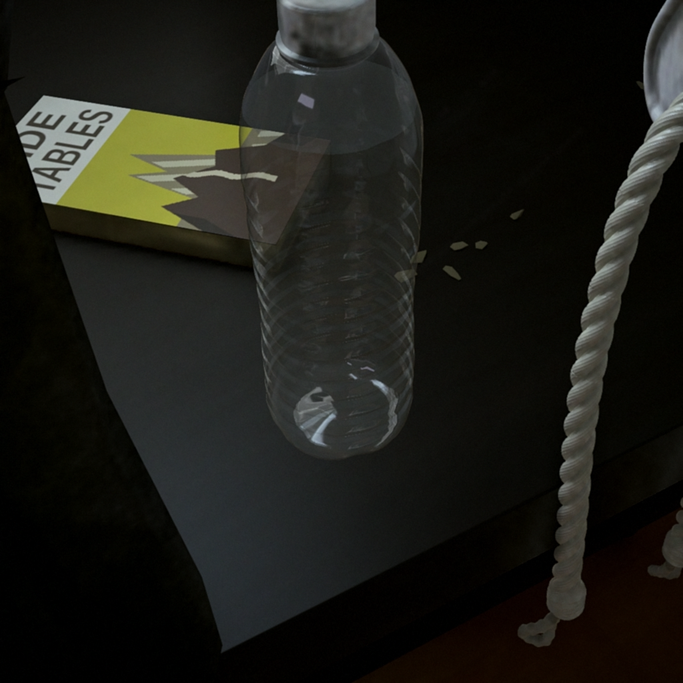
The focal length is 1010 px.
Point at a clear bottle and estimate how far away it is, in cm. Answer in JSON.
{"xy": [326, 179], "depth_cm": 31.2}
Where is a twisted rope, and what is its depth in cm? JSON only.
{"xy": [579, 419], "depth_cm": 38.1}
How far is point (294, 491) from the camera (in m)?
0.41
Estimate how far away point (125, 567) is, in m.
0.24
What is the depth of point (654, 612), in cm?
86.7
